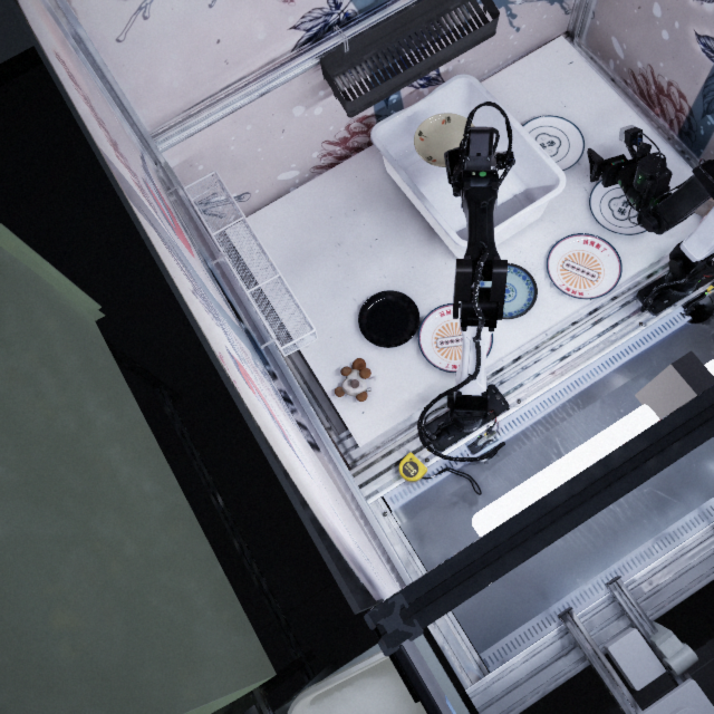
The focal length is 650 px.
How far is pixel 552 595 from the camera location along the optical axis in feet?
4.474

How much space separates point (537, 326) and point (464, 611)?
26.57 inches

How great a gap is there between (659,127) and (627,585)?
1.193 m

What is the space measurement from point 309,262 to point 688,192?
0.880 meters

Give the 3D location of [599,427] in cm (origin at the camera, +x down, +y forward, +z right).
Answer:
(16.1, 146.5, 55.1)

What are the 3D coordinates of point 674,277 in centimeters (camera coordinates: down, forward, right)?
(-18.2, 146.9, 72.3)

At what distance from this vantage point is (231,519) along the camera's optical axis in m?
2.064

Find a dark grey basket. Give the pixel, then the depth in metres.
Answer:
[376,44], 1.413 metres

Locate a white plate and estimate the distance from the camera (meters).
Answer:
(589, 264), 1.588 meters

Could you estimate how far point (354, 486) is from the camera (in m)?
1.100

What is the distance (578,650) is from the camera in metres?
1.326

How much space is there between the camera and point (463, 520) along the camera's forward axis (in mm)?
1430

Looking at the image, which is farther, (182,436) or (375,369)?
(182,436)

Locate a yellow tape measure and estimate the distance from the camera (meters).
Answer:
(416, 469), 1.444 meters

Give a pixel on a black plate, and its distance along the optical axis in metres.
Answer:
(383, 312), 1.603 metres

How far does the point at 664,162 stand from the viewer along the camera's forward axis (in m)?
1.391

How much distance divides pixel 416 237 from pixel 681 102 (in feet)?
2.470

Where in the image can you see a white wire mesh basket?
(310, 339)

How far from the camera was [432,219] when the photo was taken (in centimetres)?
160.7

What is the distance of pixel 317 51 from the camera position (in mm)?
1361

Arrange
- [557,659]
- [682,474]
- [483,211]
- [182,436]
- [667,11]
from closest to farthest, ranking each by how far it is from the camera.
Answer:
1. [483,211]
2. [557,659]
3. [682,474]
4. [667,11]
5. [182,436]

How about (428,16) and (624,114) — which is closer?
(428,16)
